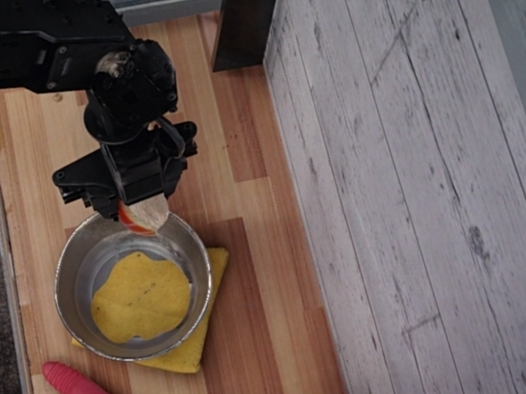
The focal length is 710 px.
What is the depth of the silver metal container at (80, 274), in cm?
53.0
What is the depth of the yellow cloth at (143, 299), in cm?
57.4
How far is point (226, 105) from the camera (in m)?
0.614
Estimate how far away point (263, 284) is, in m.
0.582
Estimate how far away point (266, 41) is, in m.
0.585
